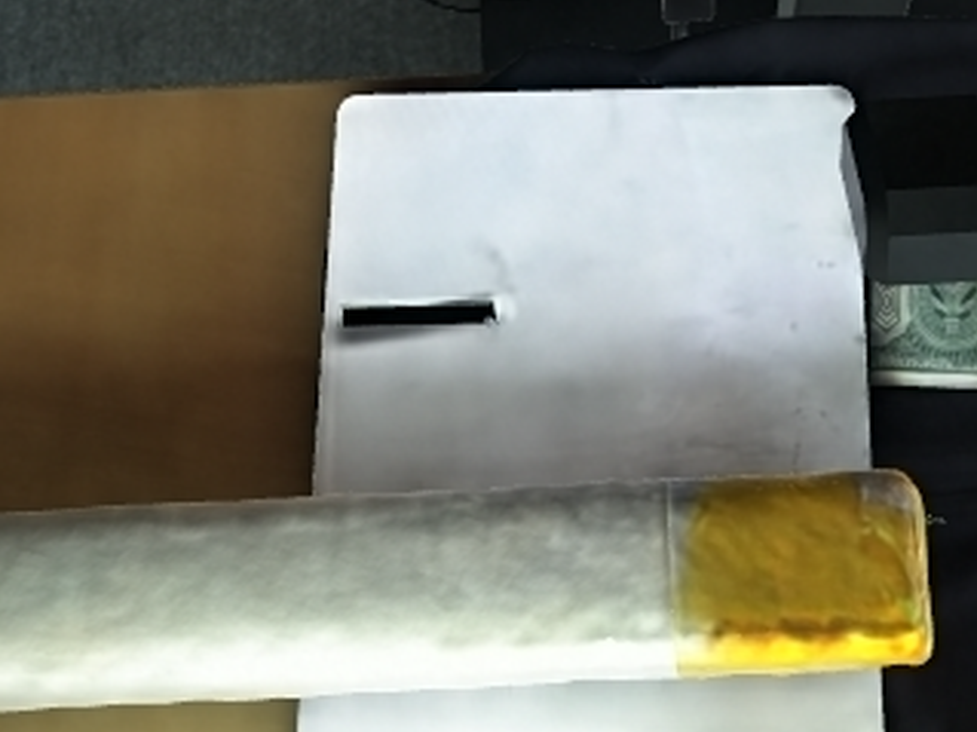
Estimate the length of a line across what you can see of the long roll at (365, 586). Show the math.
Actual span ≈ 6.3 cm
Opposite edges: (361, 493), (371, 691)
Span in the image = √((371 - 361)² + (691 - 493)²) = 198 px
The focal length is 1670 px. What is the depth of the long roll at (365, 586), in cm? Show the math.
Distance from the camera = focal length · actual span / span in the image = 1670 · 6.3 / 198 = 53.1 cm
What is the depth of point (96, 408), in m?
0.637
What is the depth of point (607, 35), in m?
1.331
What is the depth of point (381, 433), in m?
0.605
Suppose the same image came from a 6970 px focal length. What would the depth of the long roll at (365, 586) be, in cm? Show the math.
Distance from the camera = focal length · actual span / span in the image = 6970 · 6.3 / 198 = 221.8 cm
